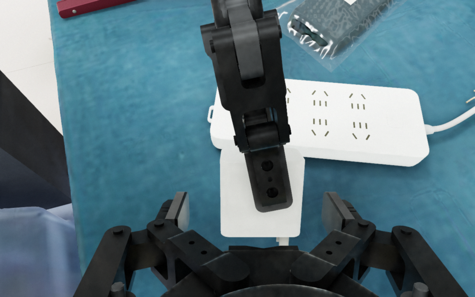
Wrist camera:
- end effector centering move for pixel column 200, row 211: left: 5.0 cm / down: 6.5 cm
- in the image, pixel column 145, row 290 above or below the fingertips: below
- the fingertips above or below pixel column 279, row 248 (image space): above
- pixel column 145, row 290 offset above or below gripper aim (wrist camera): down: 11.8 cm
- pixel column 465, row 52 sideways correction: right: 30.3 cm
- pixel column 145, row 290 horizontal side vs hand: left
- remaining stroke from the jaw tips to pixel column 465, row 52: 26.8 cm
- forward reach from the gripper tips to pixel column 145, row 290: 5.5 cm
